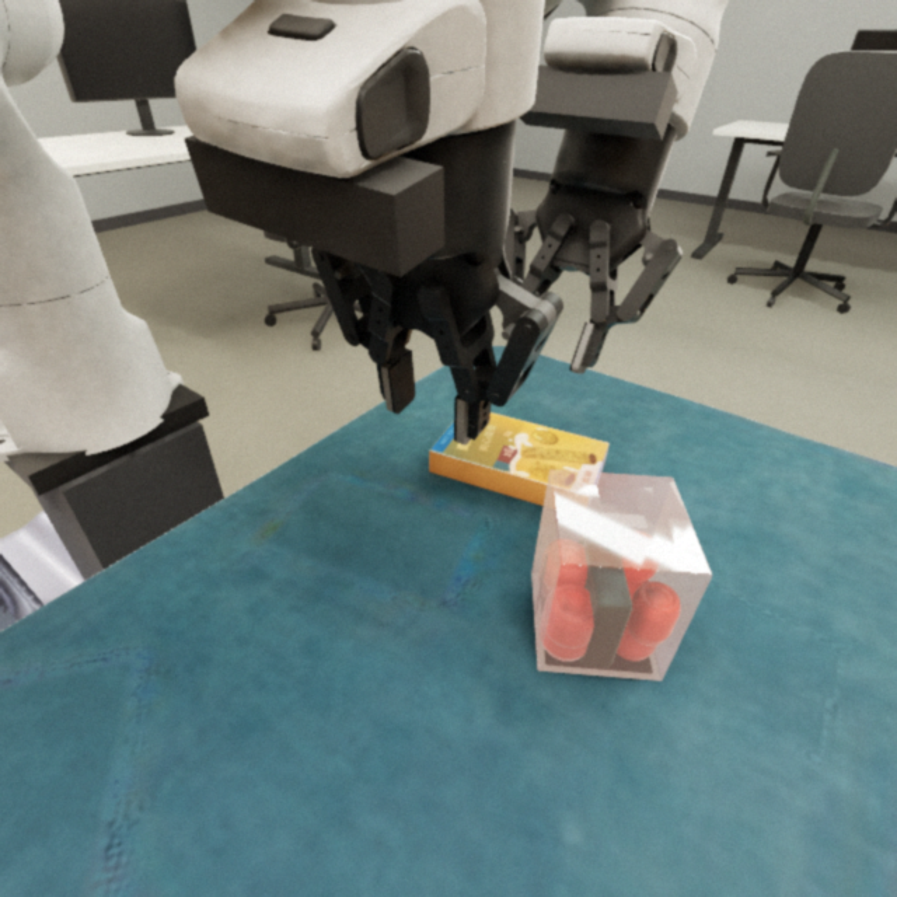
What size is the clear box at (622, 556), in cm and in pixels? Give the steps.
Actual size ≈ 13.0 cm
Opposite edges: (613, 676), (629, 475)
Size in the image = √((629 − 613)² + (676 − 475)²) = 202 px
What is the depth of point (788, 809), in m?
0.293
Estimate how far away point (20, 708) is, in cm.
32.6
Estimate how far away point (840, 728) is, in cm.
32.9
